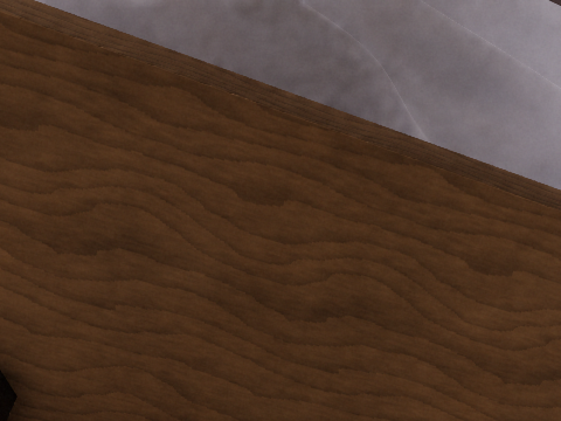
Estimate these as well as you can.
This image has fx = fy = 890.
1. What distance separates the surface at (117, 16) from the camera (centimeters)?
31.9 centimeters
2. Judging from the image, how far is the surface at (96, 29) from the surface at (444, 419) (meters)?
0.143 meters
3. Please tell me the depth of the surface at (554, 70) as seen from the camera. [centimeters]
47.2 centimeters
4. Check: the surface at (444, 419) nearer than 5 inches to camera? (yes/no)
no
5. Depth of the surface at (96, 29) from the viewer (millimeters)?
223 millimeters
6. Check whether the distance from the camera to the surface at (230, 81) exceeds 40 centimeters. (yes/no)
no
